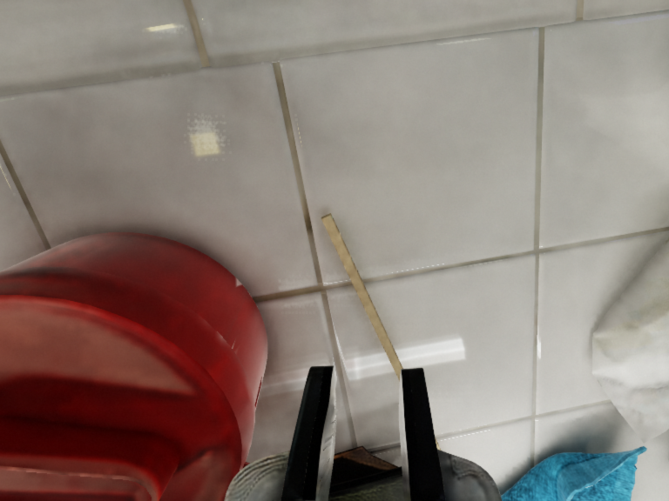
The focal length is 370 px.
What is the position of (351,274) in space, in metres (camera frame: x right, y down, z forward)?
(0.009, 0.011, 0.177)

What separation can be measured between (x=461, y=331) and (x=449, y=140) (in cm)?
10.1

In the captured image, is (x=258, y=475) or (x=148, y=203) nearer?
(x=258, y=475)

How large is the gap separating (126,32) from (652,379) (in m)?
0.31

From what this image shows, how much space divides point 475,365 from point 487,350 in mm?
11

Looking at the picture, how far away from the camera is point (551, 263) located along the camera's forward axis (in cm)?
18.1

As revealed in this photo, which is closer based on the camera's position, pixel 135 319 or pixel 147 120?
pixel 135 319

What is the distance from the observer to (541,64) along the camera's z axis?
0.15m

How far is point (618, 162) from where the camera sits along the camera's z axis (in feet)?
0.54

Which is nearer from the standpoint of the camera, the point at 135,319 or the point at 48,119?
the point at 135,319

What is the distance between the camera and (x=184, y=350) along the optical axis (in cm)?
12.3

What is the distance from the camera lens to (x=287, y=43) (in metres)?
0.15

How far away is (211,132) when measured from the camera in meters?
0.16

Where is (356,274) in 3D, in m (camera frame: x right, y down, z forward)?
(0.012, 0.012, 0.177)

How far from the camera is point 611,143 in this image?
161mm

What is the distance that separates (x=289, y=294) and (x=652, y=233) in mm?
192

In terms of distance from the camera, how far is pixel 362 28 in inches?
5.74

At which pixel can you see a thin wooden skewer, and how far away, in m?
(329, 228), 0.169 m
